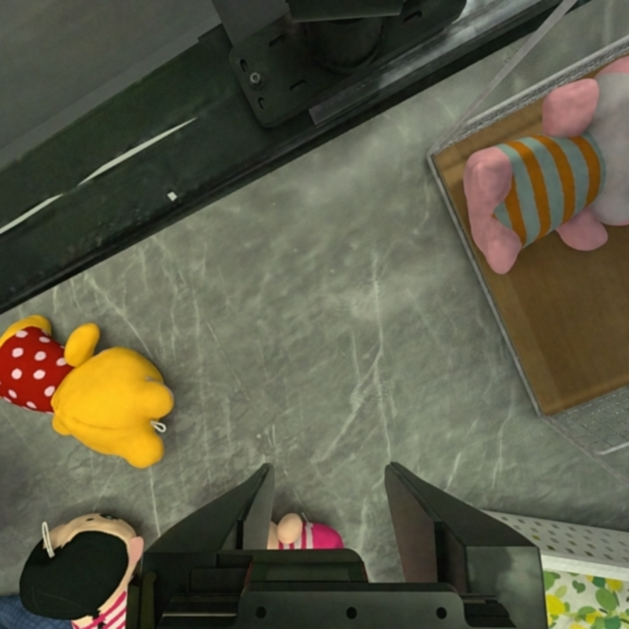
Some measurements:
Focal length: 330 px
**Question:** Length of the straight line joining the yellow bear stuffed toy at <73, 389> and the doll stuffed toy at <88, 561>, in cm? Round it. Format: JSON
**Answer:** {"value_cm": 19}

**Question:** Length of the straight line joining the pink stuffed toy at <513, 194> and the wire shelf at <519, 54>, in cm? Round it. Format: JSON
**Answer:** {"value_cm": 11}

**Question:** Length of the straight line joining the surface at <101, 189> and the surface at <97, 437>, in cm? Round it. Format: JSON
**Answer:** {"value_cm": 25}

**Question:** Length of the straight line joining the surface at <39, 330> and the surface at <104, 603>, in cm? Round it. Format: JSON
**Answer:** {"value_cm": 31}

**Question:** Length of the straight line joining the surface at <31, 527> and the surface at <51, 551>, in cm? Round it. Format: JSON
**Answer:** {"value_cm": 13}

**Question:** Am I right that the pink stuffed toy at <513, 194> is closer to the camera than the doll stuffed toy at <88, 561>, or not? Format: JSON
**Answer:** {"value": true}

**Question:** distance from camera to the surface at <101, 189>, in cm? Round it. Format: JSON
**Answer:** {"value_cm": 35}

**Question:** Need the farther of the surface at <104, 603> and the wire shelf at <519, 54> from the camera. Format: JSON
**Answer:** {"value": "surface at <104, 603>"}

